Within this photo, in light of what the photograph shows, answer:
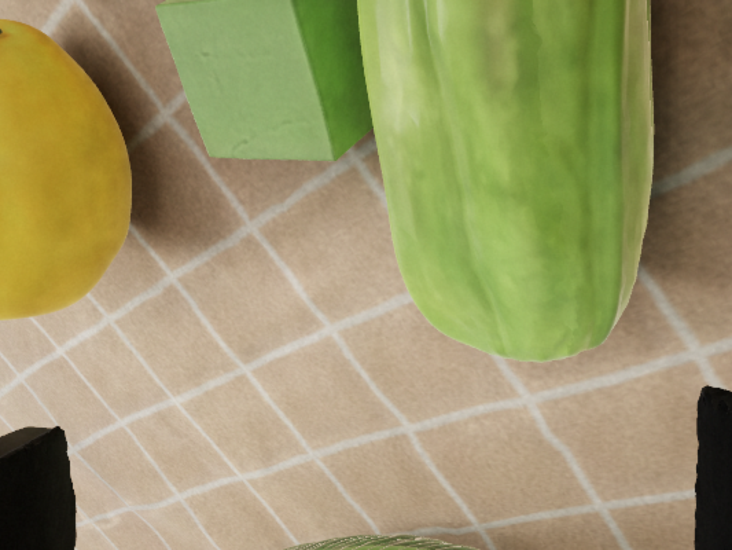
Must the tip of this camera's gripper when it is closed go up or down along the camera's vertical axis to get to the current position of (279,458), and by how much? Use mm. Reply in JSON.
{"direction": "down", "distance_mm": 37}

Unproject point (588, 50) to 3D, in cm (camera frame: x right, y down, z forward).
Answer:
(3.3, -3.3, 12.3)

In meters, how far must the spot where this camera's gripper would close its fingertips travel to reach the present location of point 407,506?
0.183

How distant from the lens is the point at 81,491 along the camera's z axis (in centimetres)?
40.8

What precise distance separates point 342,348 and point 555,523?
8.0cm

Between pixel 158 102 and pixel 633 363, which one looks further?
pixel 158 102

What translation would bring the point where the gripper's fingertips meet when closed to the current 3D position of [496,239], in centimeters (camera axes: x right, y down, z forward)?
(2.0, -3.4, 4.1)

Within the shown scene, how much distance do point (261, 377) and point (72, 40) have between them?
11.8cm

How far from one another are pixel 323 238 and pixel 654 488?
10.8 centimetres

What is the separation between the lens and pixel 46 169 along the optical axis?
0.683ft

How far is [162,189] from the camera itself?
25.3 centimetres

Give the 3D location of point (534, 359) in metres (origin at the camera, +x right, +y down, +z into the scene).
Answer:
(0.032, 0.016, 0.160)

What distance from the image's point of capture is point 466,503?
26.0 cm

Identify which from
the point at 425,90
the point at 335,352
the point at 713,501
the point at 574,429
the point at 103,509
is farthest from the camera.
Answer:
the point at 103,509

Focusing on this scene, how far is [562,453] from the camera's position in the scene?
0.741 feet

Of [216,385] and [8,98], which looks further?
[216,385]

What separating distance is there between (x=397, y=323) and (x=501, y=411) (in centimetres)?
3.7

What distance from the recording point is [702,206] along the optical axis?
0.548 ft

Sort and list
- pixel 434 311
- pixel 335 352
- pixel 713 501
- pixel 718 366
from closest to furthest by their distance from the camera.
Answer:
1. pixel 713 501
2. pixel 434 311
3. pixel 718 366
4. pixel 335 352

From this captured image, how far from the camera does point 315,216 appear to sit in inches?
8.87

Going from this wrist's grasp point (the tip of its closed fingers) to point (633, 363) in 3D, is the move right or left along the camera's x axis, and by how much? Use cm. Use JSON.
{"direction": "right", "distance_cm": 6.1}

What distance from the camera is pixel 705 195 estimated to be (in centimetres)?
16.5

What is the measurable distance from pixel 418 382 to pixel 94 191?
102mm

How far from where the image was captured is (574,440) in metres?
0.221

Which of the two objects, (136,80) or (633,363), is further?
(136,80)

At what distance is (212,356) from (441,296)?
5.78 inches

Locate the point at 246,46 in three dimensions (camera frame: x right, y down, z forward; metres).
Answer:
(-0.023, -0.044, 0.161)
